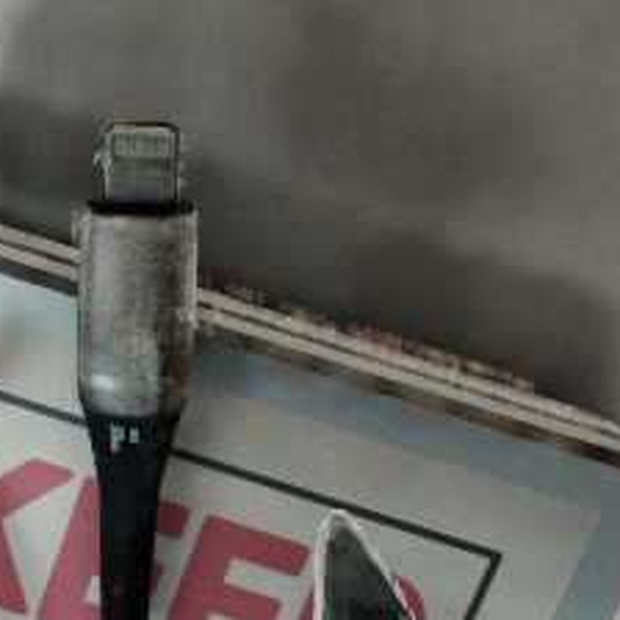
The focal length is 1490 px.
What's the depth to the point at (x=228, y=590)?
About 15 cm.

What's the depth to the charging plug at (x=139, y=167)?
About 13 cm.

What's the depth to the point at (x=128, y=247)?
About 13 cm.

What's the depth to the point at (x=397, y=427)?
About 14 cm.

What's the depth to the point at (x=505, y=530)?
About 15 cm.

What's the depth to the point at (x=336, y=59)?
About 15 cm.

